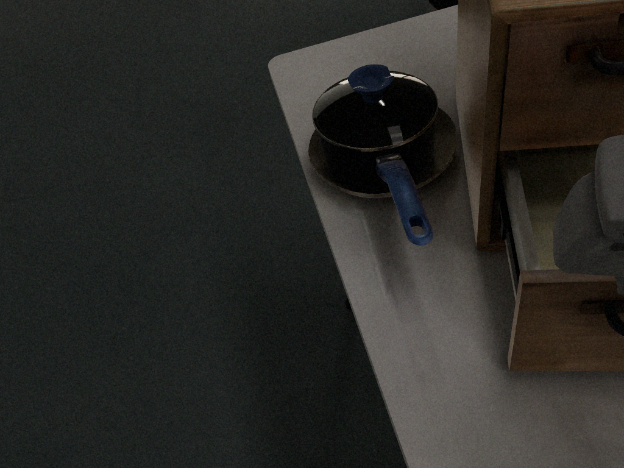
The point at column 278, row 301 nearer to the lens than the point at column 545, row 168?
no
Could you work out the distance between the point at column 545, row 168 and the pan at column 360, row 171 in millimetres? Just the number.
235
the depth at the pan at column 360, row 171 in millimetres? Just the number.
871
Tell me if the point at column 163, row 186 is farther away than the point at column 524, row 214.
yes
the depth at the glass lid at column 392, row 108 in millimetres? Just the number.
858
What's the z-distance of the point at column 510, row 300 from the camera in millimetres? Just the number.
756
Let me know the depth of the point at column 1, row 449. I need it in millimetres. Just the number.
1597
